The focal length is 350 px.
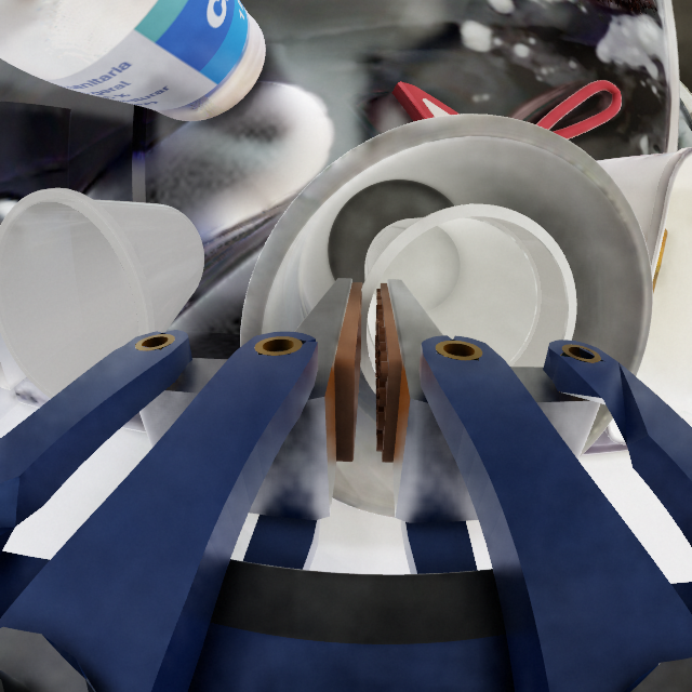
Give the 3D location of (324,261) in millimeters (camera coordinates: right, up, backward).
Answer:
(-12, 50, -200)

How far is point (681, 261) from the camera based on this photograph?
17.5 centimetres

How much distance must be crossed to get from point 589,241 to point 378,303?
7.1 cm

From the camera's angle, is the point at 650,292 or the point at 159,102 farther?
the point at 159,102

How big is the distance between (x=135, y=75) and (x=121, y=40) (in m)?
0.02

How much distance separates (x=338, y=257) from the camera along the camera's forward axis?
0.22m

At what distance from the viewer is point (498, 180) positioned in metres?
0.11

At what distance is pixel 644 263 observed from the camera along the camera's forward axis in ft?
0.22

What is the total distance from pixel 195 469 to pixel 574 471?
0.091ft

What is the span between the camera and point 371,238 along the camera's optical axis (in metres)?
0.21

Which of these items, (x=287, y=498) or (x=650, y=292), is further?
(x=650, y=292)

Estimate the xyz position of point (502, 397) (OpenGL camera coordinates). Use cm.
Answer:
(1.5, -0.5, -3.1)

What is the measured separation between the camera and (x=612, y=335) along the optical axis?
0.09 meters

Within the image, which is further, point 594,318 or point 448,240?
point 448,240

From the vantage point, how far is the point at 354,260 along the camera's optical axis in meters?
0.22

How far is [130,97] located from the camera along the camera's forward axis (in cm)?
10.3

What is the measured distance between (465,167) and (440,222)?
45mm
